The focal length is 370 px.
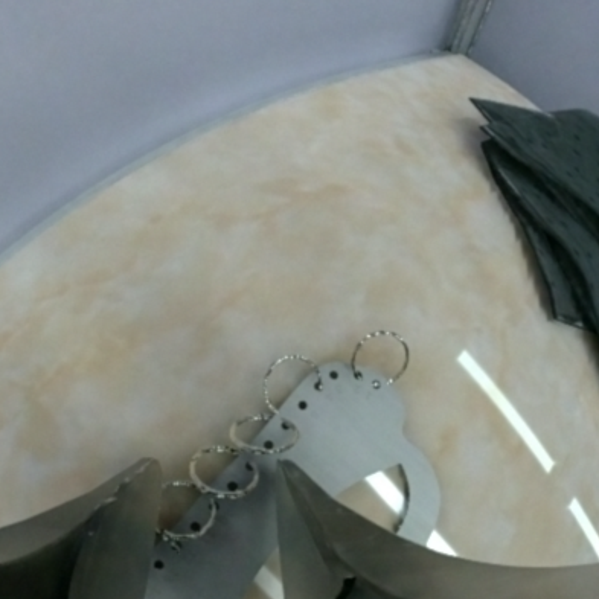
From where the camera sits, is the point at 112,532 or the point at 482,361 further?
the point at 482,361

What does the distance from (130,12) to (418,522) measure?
0.928ft

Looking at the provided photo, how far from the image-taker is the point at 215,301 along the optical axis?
154mm

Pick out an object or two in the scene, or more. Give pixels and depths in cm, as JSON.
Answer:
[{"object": "dark grey folded cloth", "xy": [589, 186], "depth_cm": 20.8}]

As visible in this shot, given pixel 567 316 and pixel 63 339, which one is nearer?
pixel 63 339

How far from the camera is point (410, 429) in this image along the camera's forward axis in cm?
14.1

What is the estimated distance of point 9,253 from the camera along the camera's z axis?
0.540ft

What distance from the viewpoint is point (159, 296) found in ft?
0.495

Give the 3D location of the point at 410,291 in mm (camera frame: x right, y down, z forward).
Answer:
(53, -5, 173)

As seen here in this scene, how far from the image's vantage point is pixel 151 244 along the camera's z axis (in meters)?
0.163

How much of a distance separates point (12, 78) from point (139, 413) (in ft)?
0.593

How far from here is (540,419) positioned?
0.504ft

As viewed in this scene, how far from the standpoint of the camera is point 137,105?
205 millimetres

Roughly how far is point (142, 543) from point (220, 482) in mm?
41

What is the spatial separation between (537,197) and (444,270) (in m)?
0.107

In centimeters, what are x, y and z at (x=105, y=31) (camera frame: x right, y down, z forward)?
(-9.4, -15.5, 14.9)

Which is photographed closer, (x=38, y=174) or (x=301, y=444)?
(x=301, y=444)

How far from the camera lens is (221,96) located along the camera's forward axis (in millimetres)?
255
